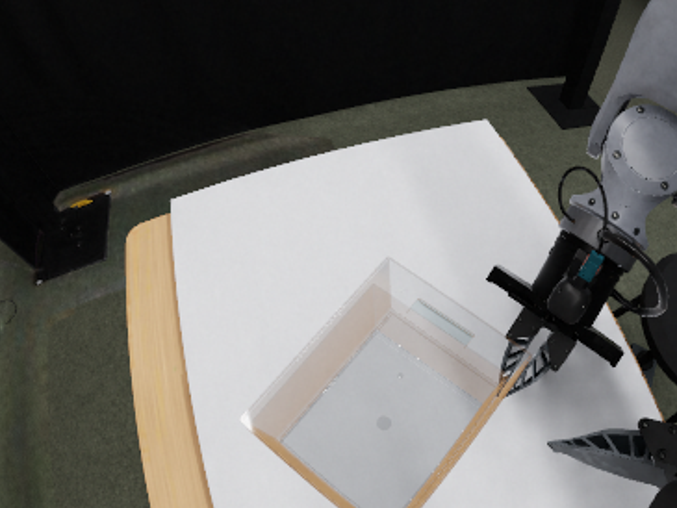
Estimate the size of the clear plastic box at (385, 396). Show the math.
Physical span ≈ 18.9 cm
Endpoints: (311, 485), (461, 306)
Span in the image = √((461 - 311)² + (485 - 306)²) = 234 px
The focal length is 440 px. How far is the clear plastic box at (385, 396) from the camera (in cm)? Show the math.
Depth = focal length · physical span / span in the image = 440 · 18.9 / 234 = 35.5 cm
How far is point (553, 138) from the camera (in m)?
1.59
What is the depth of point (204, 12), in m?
1.09
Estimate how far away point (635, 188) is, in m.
0.29
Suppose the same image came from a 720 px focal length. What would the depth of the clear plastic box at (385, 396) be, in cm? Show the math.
Depth = focal length · physical span / span in the image = 720 · 18.9 / 234 = 58.2 cm
